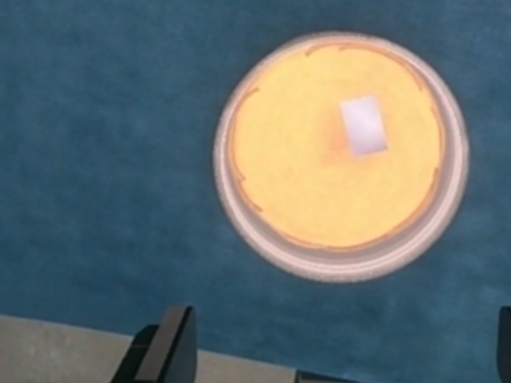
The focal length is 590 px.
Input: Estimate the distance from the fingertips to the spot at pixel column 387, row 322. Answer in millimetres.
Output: 114 mm
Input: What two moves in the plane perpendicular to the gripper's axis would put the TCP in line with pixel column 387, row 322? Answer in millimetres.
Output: right 27 mm, down 52 mm
